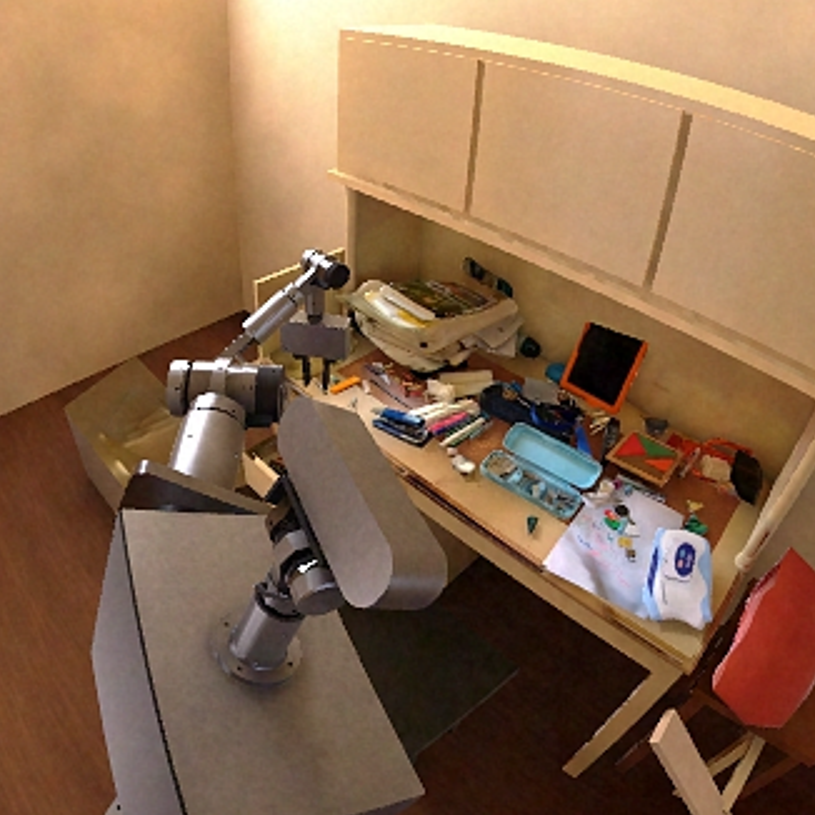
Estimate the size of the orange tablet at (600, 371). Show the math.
Real size ~ 18.7 cm
Edges: (587, 402), (618, 332)
Apparent size = sqrt((618 - 587)**2 + (402 - 332)**2) = 77 px
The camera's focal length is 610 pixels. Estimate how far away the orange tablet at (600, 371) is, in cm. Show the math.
Distance from the camera = focal length * real size / apparent size = 610 * 18.7 / 77 = 148.1 cm
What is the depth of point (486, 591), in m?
1.792
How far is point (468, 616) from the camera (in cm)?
171.4
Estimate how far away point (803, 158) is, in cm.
69.3
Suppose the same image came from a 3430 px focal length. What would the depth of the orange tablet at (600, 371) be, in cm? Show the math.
Distance from the camera = focal length * real size / apparent size = 3430 * 18.7 / 77 = 833.0 cm
